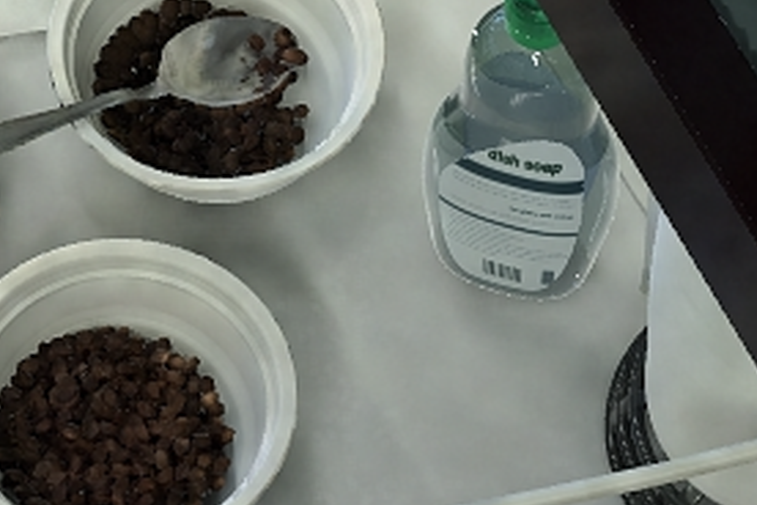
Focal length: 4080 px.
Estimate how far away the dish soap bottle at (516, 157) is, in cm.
180.9
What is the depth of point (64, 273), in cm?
181.6
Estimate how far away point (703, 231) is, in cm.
116.4
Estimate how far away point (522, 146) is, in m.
1.75
